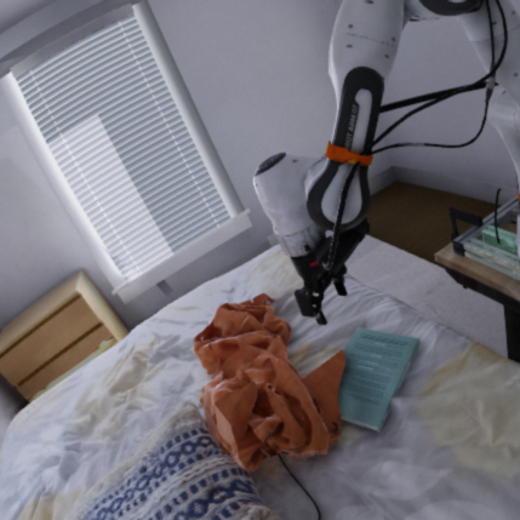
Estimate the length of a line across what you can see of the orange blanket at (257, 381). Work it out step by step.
Actual size ≈ 34.1 cm
Edge pixels: (202, 394), (345, 363)
Size in pixels = sqrt((345 - 202)^2 + (394 - 363)^2) = 146 px
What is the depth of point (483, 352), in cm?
76.9
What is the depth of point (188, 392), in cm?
102.1
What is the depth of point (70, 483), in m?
0.873
